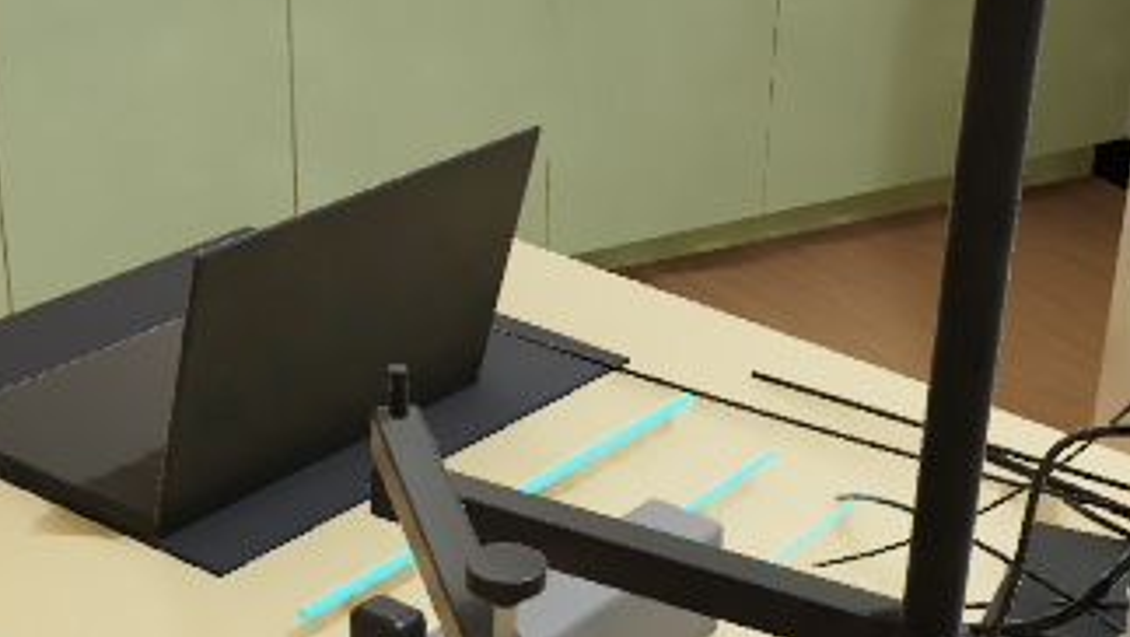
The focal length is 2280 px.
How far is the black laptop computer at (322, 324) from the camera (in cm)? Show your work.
Real span ≈ 40.6 cm
Edge pixels: (14, 479), (517, 227)
Span in pixels = √((517 - 14)² + (479 - 227)²) = 563 px
Distance = focal length · real span / span in pixels = 2280 · 40.6 / 563 = 164.4 cm
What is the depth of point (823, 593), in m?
0.992
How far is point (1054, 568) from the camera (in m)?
1.507
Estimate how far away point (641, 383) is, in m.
1.826
